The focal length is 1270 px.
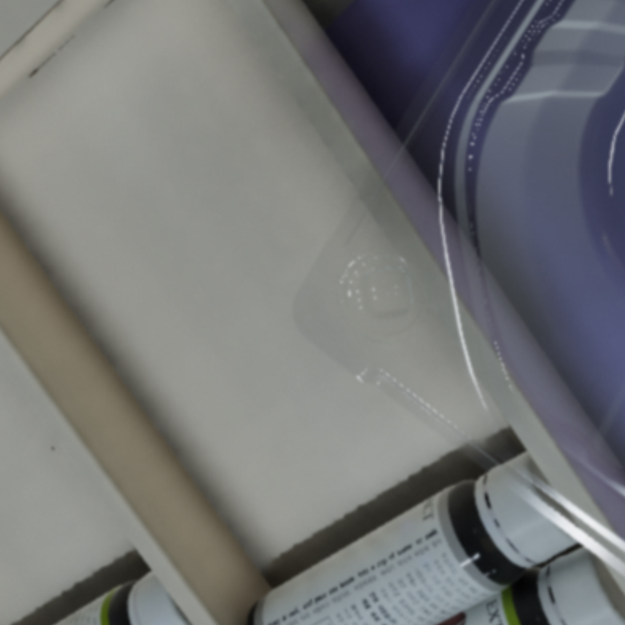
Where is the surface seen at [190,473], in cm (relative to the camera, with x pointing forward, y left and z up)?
(29.5, 2.8, -3.7)

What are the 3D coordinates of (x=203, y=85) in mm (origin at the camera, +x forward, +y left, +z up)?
(267, 23, 47)

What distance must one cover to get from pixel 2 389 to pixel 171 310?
52 mm

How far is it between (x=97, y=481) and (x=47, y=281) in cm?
4.9

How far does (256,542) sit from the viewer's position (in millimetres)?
294

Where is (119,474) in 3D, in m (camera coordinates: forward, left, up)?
(0.276, 0.042, -0.035)

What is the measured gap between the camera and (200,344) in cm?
28.5

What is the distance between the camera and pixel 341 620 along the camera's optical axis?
264mm

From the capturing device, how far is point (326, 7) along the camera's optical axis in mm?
257

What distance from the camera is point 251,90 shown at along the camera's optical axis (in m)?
0.263

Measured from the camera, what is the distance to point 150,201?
0.915ft

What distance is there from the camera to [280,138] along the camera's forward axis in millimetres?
264

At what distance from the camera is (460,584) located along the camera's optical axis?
252mm

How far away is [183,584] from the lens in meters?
0.274

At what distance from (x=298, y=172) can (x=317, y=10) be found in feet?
0.106
